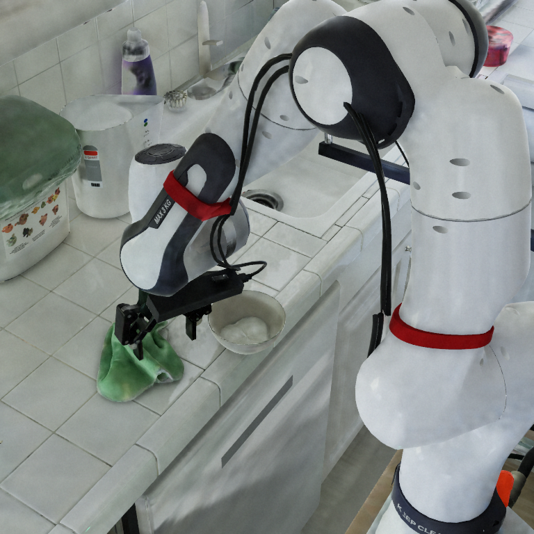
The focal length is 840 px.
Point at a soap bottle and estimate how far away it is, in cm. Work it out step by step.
Pixel: (140, 70)
Opposite edges: (122, 61), (151, 61)
Apparent span = 151 - 122 = 29 px
True span ≈ 6.2 cm
Distance = focal length · true span / apparent span = 840 · 6.2 / 29 = 179.6 cm
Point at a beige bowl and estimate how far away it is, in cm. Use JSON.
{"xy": [254, 320], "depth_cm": 140.1}
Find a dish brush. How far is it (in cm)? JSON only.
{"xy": [173, 105], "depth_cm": 192.9}
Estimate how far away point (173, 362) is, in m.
1.346
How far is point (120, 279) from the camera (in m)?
1.506
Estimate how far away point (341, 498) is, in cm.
222.7
